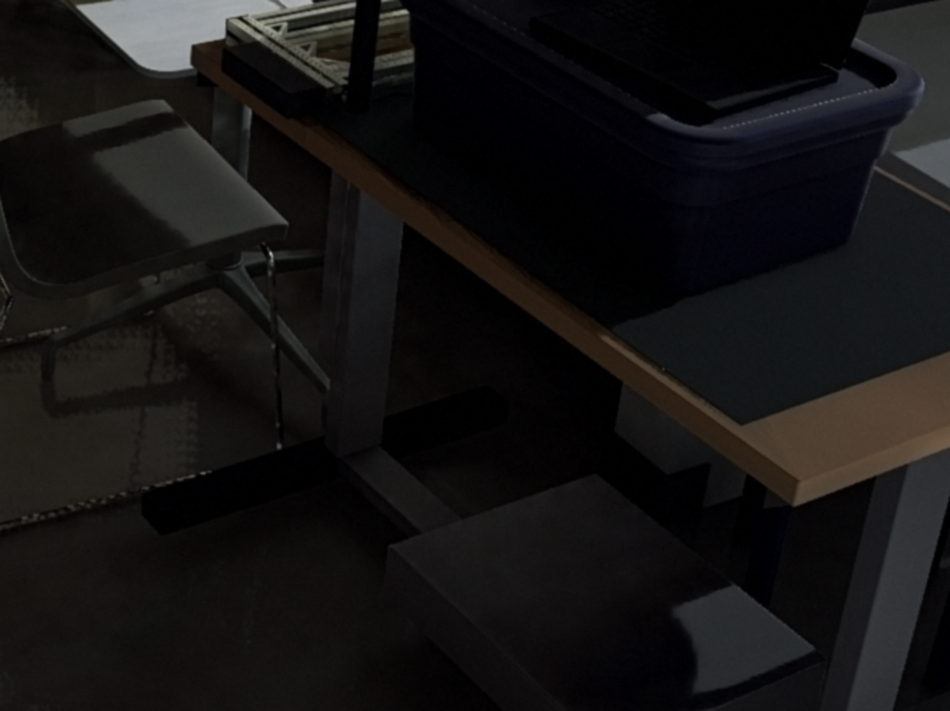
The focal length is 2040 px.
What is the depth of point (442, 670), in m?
3.03
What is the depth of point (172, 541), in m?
3.25
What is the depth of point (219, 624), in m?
3.09
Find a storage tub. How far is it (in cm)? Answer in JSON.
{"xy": [537, 153], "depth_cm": 248.0}
